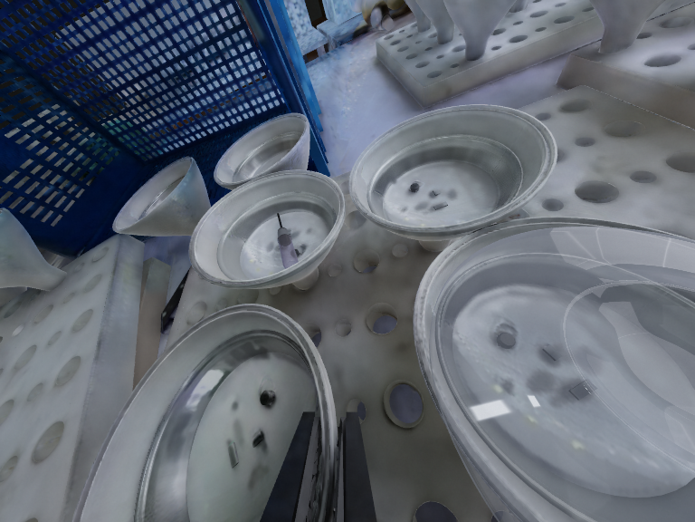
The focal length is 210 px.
<question>How far is the spot at pixel (524, 22) from me, looking through this camera? (in inches) Reply in plain English.</question>
<answer>Somewhere near 14.7 in.</answer>
<question>Distance of the spot at pixel (240, 391) from camera < 6.8 in?</question>
<answer>Yes.</answer>
<question>I'd like the distance from the camera to the blue plastic crate at (107, 192). (in inches) Reply in plain English.</question>
<answer>21.2 in, roughly.</answer>
<question>Measure the straight-line distance from the spot at pixel (17, 497) to the blue plastic crate at (107, 192). (in inches) Reply in plain English.</question>
<answer>About 25.4 in apart.</answer>
<question>depth from camera for the spot at pixel (138, 335)
(in inches) Reply in plain English.</question>
<answer>10.3 in from the camera.</answer>
<question>What's the z-distance of the spot at pixel (90, 307) from the camera? (in inches) Reply in plain English.</question>
<answer>About 9.7 in from the camera.</answer>
<question>Work out which of the spot at pixel (17, 497) and the spot at pixel (216, 498) is closer to the camera. Reply in plain English.</question>
<answer>That's the spot at pixel (216, 498).</answer>
<question>How far off is the spot at pixel (216, 309) from whoever took this picture? (in inches) Reply in plain English.</question>
<answer>About 9.4 in from the camera.</answer>
